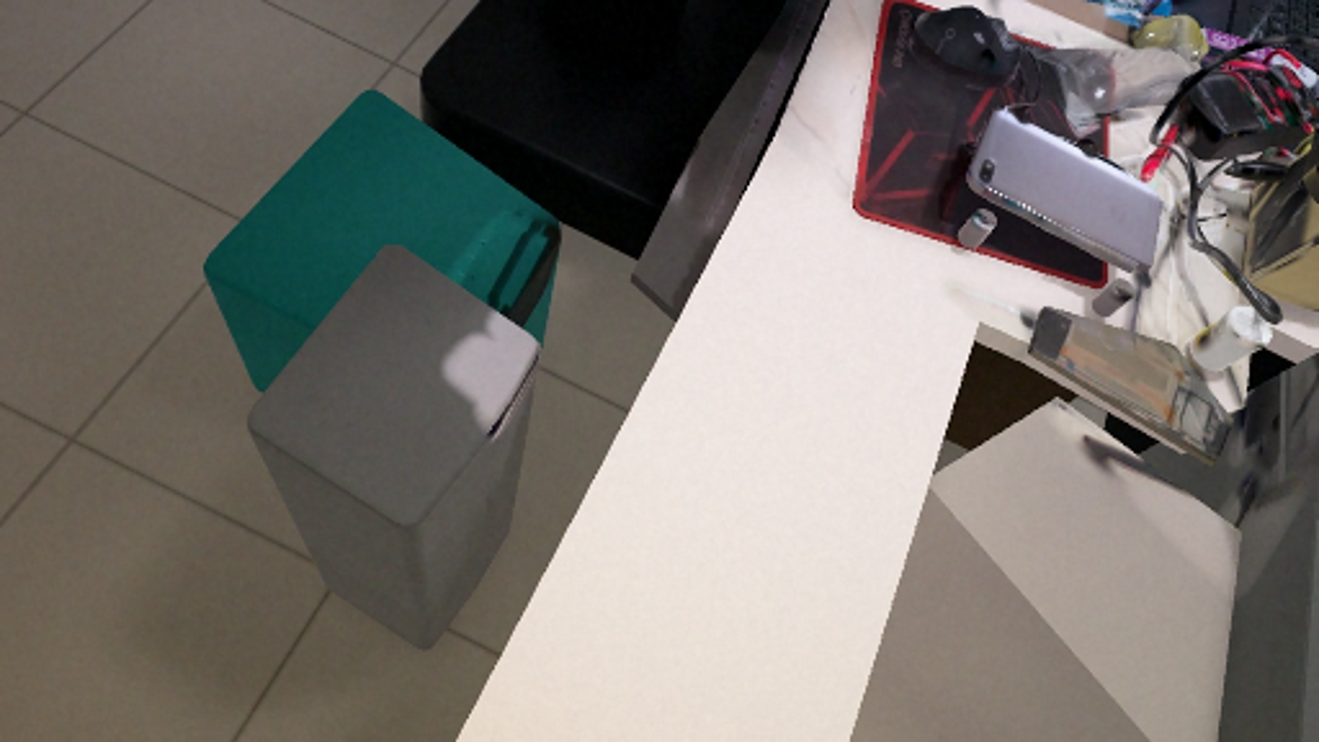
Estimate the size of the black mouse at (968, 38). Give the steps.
True size: about 9.3 cm
Edges: (920, 16), (1019, 61)
Size in the image = sqrt((1019 - 920)^2 + (61 - 16)^2) = 109 px
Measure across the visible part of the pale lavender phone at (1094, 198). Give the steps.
True size: about 15.2 cm
Edges: (976, 137), (1159, 232)
Size in the image = sqrt((1159 - 976)^2 + (232 - 137)^2) = 206 px
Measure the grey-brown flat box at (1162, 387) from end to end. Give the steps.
True size: about 15.9 cm
Edges: (1039, 311), (1231, 430)
Size in the image = sqrt((1231 - 1039)^2 + (430 - 311)^2) = 226 px
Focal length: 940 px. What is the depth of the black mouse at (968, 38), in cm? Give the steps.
Distance from the camera = focal length * true size / size in the image = 940 * 9.3 / 109 = 80.2 cm
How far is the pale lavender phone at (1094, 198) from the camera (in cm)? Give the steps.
Distance from the camera = focal length * true size / size in the image = 940 * 15.2 / 206 = 69.4 cm
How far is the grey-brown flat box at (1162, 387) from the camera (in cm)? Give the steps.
Distance from the camera = focal length * true size / size in the image = 940 * 15.9 / 226 = 66.1 cm
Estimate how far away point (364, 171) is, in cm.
115.3
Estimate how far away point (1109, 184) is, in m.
0.71
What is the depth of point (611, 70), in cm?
142.6
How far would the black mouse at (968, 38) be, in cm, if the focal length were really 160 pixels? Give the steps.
Distance from the camera = focal length * true size / size in the image = 160 * 9.3 / 109 = 13.7 cm
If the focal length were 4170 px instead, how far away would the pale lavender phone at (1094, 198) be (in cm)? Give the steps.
Distance from the camera = focal length * true size / size in the image = 4170 * 15.2 / 206 = 307.7 cm
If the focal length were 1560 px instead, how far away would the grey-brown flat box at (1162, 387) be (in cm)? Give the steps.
Distance from the camera = focal length * true size / size in the image = 1560 * 15.9 / 226 = 109.8 cm
